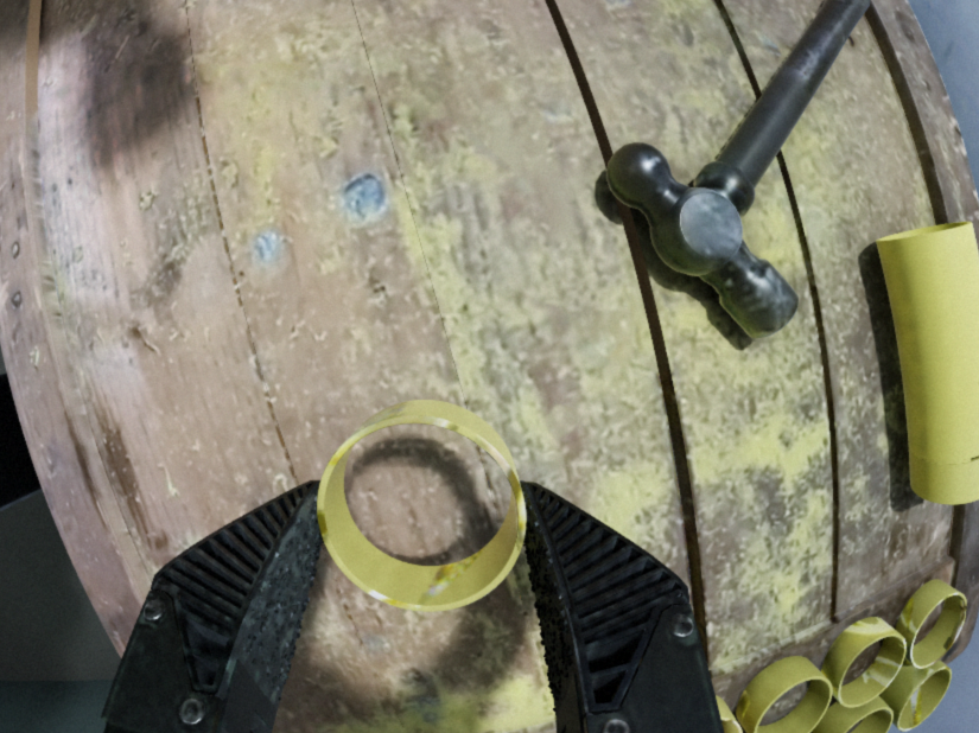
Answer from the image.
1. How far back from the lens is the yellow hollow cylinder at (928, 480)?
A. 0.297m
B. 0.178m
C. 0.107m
B
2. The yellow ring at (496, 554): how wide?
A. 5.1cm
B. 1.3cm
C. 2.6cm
A
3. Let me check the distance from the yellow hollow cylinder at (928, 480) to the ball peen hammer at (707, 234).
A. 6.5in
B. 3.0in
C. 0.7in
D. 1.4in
A
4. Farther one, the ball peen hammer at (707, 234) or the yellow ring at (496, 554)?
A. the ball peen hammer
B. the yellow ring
A
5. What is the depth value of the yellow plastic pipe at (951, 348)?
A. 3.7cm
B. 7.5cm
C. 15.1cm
C
